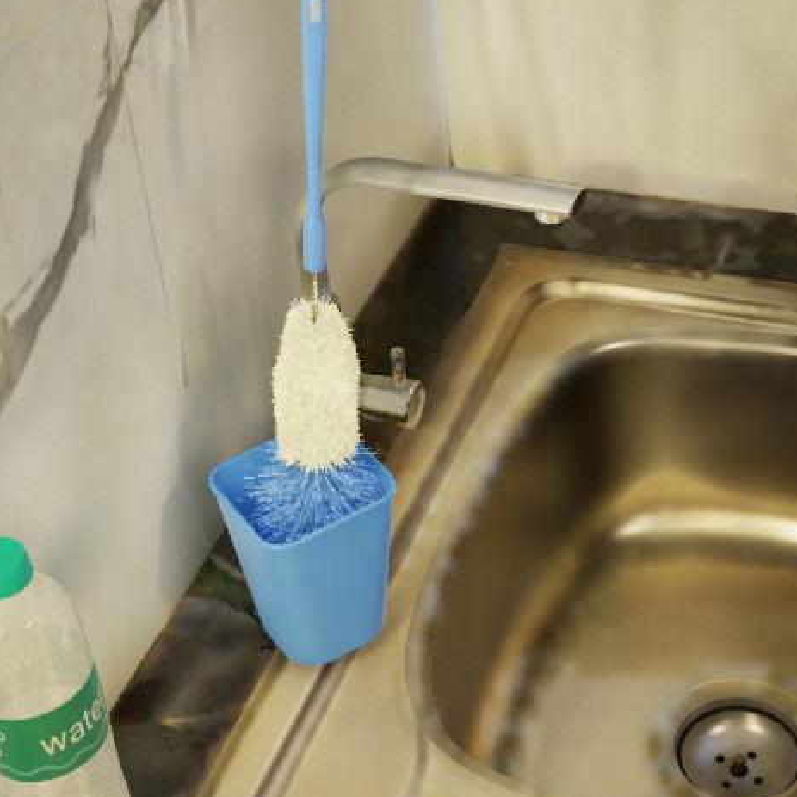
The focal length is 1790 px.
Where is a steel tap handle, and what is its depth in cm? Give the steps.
Location: (393, 395)
Edge pixels: (370, 380), (425, 393)
Span in pixels = sqrt((425 - 370)^2 + (393 - 380)^2) = 57 px
Actual span ≈ 3.5 cm
Depth = focal length * actual span / span in pixels = 1790 * 3.5 / 57 = 109.9 cm
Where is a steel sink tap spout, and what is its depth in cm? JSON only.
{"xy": [470, 186], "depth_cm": 96.8}
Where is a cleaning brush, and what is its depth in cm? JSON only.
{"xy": [324, 424], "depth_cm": 92.4}
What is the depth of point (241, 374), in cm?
109.2
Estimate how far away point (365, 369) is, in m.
1.222
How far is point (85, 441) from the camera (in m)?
0.917
